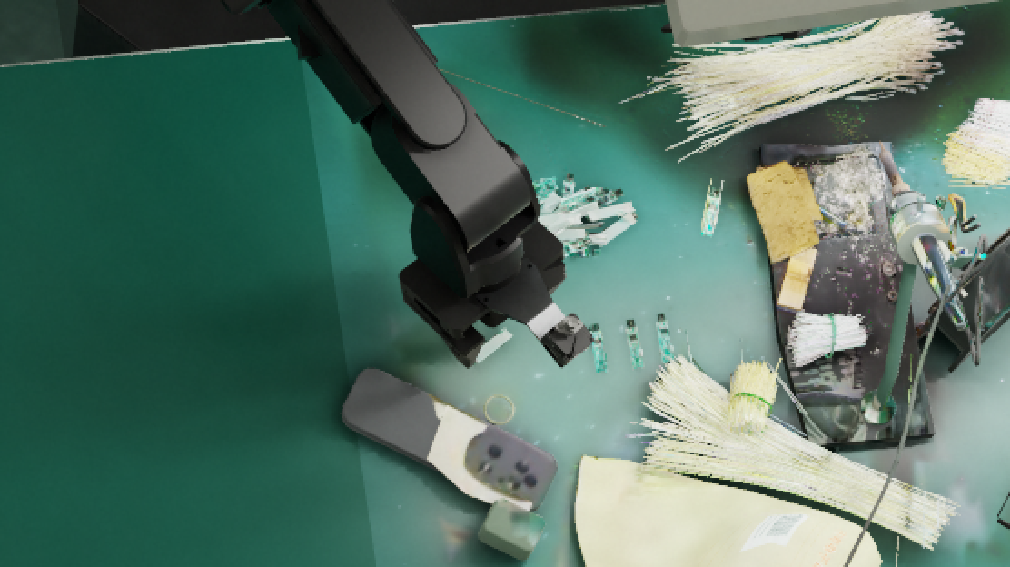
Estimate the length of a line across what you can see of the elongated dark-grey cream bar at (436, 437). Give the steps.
Actual span ≈ 15.8 cm
Endpoints: (348, 393), (546, 492)
Apparent span = √((546 − 348)² + (492 − 393)²) = 221 px
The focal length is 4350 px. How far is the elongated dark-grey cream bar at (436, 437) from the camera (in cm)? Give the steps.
Depth = focal length × actual span / apparent span = 4350 × 15.8 / 221 = 311.0 cm
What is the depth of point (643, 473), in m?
3.123
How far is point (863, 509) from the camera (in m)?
3.113
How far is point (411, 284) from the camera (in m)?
3.017
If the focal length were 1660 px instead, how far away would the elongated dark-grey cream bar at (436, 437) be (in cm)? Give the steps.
Depth = focal length × actual span / apparent span = 1660 × 15.8 / 221 = 118.7 cm
